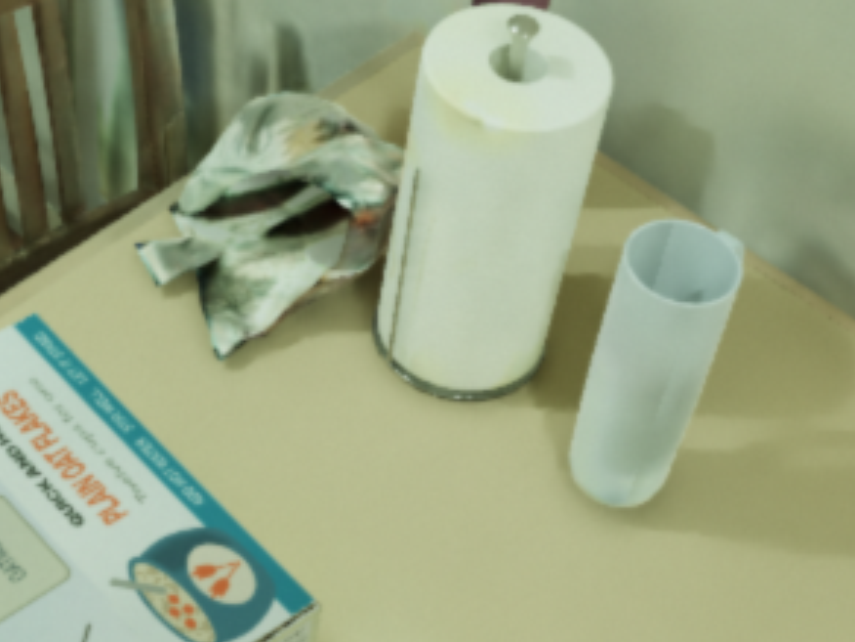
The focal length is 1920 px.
How far from the camera would you say the paper towel roll @ [464, 312] is?
A. 72 cm B. 288 cm C. 144 cm D. 36 cm
-> C. 144 cm
the depth at the tall white mug @ [645, 362]?
A. 81 cm B. 132 cm
-> B. 132 cm
From where this photo was taken, how far away is the crumpled bag @ [264, 218]?
A. 454 cm B. 162 cm C. 272 cm D. 760 cm
-> B. 162 cm
Would the tall white mug @ [645, 362] go between two walls 5 cm apart?
A. No B. Yes
-> A. No
Work out how far the carton box @ [24, 479] is from the camera's viewpoint.
A. 41 cm B. 118 cm C. 69 cm
-> B. 118 cm
